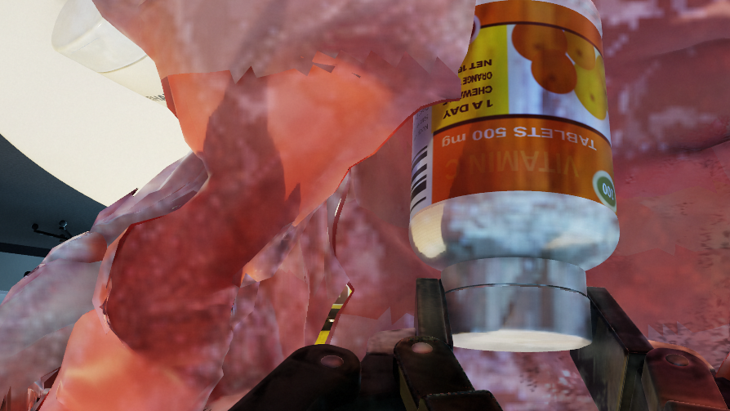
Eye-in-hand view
Query: Do you think the spot at pixel (428, 398) or the spot at pixel (102, 111) is closer to the camera? Answer in a sentence.
Result: From the camera's viewpoint, the closer of the spot at pixel (428, 398) and the spot at pixel (102, 111) is the spot at pixel (428, 398).
Query: Kindly provide the distance between the spot at pixel (102, 111) and the spot at pixel (428, 398). Answer in a sentence.
Result: From the spot at pixel (102, 111) to the spot at pixel (428, 398) it is 29.3 cm.
Query: What's the distance from my viewpoint to the spot at pixel (558, 372)? Use a full sentence.
Result: The camera's distance to the spot at pixel (558, 372) comes out to 19.6 cm.
Query: Distance of the spot at pixel (3, 104) from the lens? Answer in a sentence.
Result: From the viewpoint of this photo, the spot at pixel (3, 104) is 33.1 cm away.
